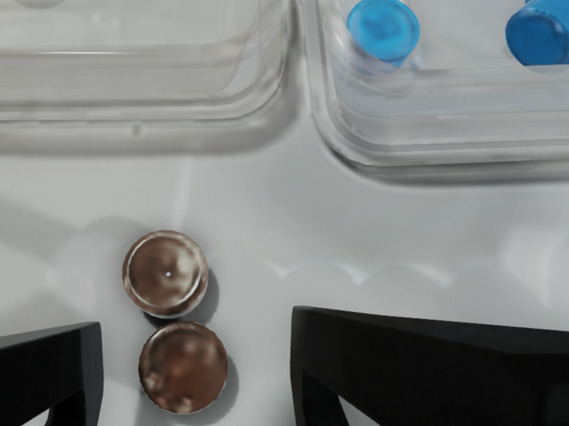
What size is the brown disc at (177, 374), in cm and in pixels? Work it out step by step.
True size ≈ 2.0 cm
Opposite edges: (157, 406), (209, 328)
Size in pixels = √((209 - 157)² + (406 - 328)²) = 94 px
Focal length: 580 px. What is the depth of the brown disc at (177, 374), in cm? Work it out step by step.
Depth = focal length × true size / size in pixels = 580 × 2.0 / 94 = 12.3 cm
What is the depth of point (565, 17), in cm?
14.0
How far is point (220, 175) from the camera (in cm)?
15.1
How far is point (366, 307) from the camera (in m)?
0.142
